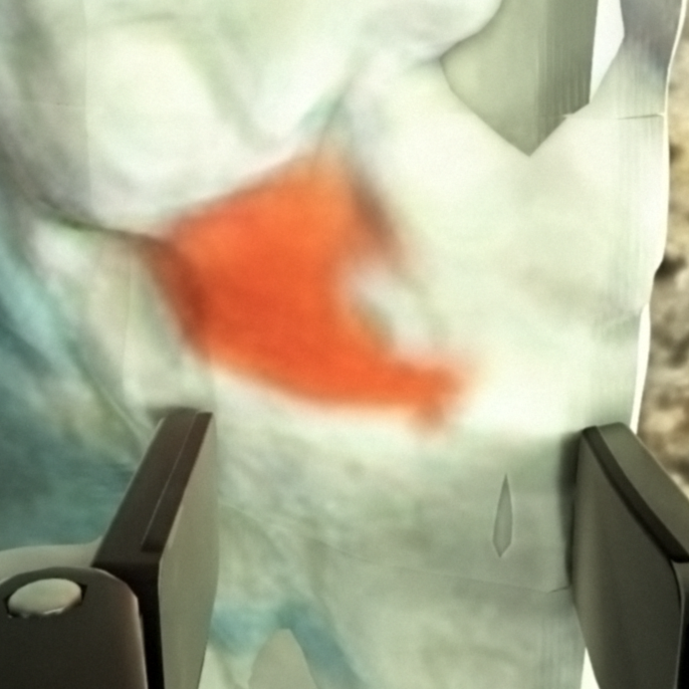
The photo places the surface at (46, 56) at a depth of 100 millimetres.
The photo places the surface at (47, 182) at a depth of 104 millimetres.
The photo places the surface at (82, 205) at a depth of 102 millimetres.
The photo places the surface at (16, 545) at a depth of 141 millimetres.
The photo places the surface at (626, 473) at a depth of 92 millimetres.
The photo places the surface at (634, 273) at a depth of 97 millimetres.
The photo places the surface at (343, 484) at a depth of 110 millimetres.
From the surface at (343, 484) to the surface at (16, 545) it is 59 millimetres.
